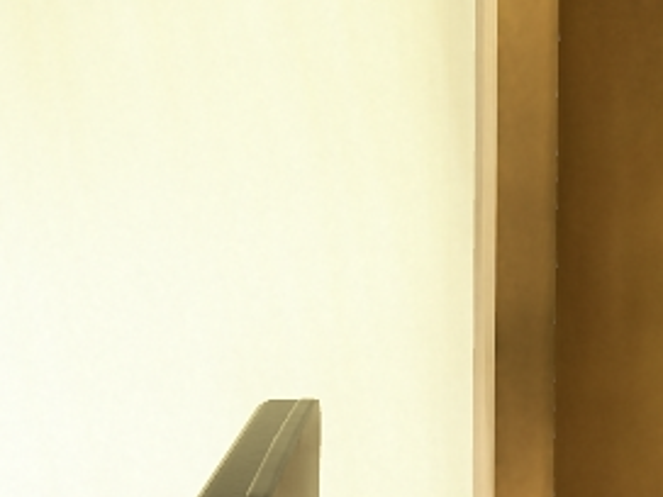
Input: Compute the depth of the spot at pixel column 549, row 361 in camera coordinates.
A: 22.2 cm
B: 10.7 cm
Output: B
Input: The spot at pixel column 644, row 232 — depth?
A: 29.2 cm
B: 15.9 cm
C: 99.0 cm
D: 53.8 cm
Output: B
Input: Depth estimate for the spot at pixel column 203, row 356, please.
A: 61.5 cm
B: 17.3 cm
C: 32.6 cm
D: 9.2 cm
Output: B
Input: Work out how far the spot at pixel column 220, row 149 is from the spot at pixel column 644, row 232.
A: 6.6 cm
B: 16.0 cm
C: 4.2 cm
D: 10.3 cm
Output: A
